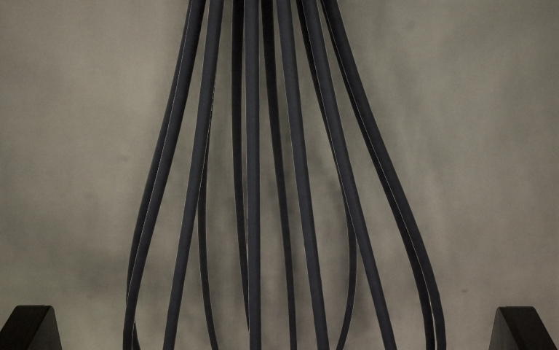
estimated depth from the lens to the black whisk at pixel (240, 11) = 8.9 cm
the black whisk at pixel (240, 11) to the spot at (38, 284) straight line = 9.0 cm
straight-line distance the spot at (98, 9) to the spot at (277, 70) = 3.2 cm
